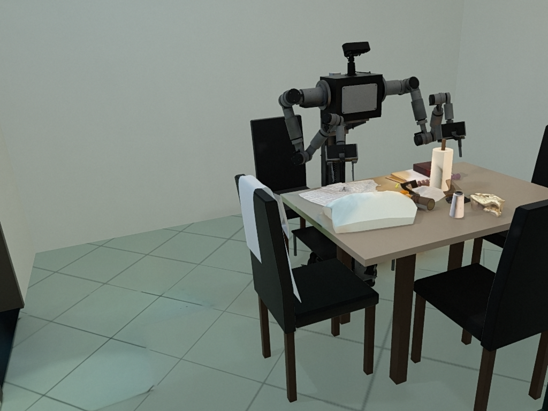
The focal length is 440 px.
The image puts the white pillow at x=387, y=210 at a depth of 188 cm.
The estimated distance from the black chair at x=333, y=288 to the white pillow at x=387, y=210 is 44 cm.
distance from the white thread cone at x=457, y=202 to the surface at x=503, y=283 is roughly 43 cm
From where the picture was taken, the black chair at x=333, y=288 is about 203 cm away.
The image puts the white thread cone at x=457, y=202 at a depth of 189 cm.
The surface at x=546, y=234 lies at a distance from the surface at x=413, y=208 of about 52 cm.
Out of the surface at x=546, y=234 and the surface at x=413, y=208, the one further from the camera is the surface at x=413, y=208.
